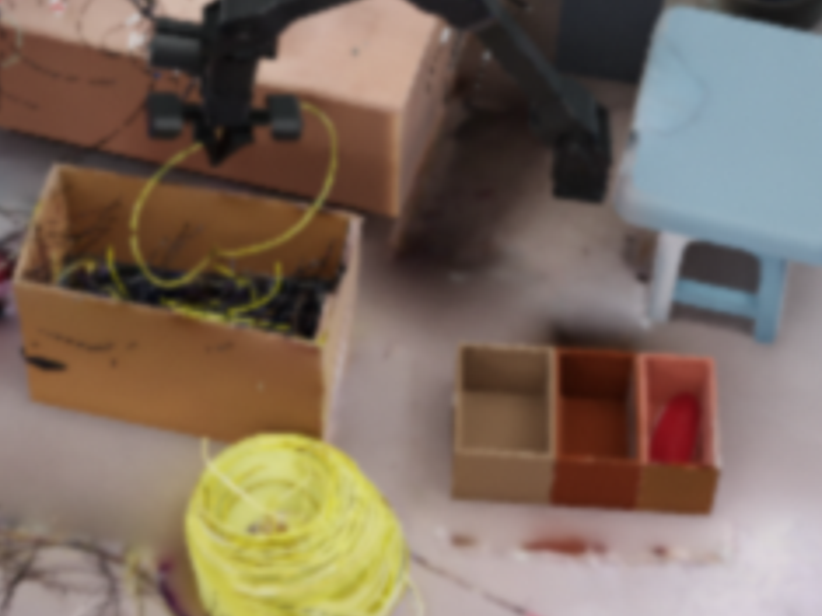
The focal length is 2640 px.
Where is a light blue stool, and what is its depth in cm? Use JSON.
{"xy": [781, 124], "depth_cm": 343.6}
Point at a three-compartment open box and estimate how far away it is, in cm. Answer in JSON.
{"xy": [568, 435], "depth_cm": 332.8}
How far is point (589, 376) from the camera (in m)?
3.336
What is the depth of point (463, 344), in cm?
331.2
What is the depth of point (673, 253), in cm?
338.0
